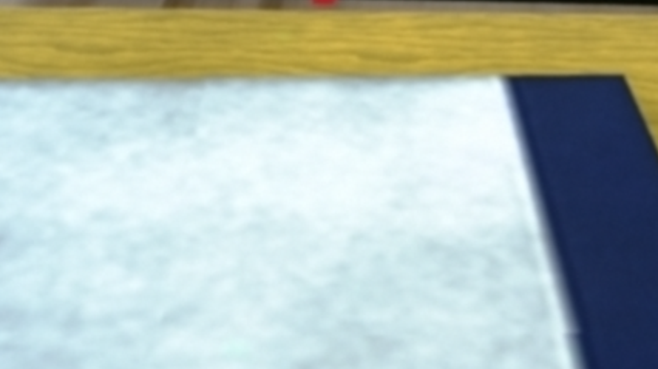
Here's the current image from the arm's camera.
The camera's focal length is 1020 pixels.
Which is the more faraway one, point (x=44, y=329) or point (x=376, y=70)?
Looks like point (x=376, y=70).

Which is the more faraway one, point (x=556, y=90) or point (x=488, y=17)?
Looks like point (x=488, y=17).

Which is the more faraway one, point (x=198, y=255) or point (x=416, y=110)?
Looks like point (x=416, y=110).

What distance is point (x=196, y=161) from the camera at, in inches?
The camera is 6.7 in from point (x=196, y=161).

Using depth, how far is point (x=416, y=110) from point (x=44, y=329), in inches?
approx 3.1 in

